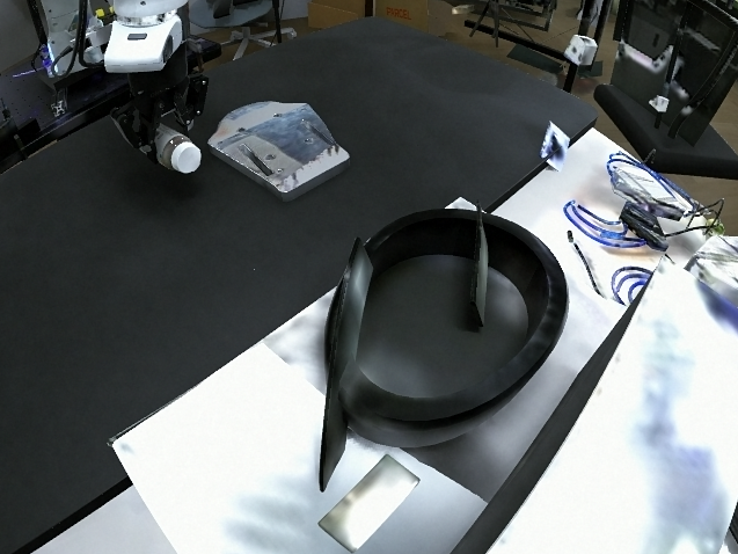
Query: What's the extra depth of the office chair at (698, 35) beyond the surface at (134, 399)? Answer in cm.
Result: 60.5
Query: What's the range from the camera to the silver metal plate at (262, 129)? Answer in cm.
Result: 68.9
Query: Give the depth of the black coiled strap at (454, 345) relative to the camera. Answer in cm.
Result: 35.3
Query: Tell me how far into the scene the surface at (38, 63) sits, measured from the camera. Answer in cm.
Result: 100.9
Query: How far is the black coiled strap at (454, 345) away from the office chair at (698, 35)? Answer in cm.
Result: 142.4
